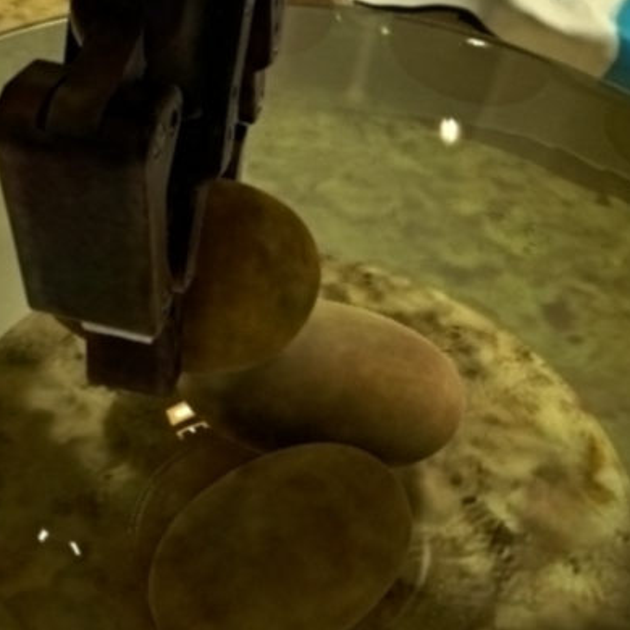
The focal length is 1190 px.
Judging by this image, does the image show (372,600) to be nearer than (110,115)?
No

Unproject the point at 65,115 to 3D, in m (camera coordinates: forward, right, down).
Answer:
(0.191, -0.041, -0.032)

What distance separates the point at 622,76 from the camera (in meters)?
0.490

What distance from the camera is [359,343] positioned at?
34.6 centimetres

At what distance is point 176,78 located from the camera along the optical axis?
22.1cm

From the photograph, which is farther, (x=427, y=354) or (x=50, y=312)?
(x=427, y=354)

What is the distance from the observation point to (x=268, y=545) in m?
0.294

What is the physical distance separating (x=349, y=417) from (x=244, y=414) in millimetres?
30

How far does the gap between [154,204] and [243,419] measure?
152 millimetres

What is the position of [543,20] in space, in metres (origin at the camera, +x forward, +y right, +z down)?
(0.488, 0.094, -0.121)

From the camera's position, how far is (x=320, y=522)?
11.87 inches

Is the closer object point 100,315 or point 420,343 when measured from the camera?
point 100,315

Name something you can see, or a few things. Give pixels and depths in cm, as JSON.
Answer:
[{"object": "brown potato", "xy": [293, 577], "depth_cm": 29.3}]

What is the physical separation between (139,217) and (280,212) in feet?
0.297

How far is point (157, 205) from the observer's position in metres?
0.206

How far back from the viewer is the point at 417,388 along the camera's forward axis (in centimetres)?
34.6

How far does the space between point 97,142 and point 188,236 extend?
2.27 inches

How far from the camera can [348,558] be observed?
30.3cm
